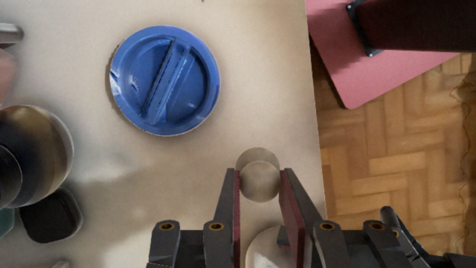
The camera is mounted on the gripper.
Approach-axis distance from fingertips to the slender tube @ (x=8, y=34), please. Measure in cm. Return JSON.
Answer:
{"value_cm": 6.7}
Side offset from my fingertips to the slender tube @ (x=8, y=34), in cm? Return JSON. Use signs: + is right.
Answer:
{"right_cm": -18.3}
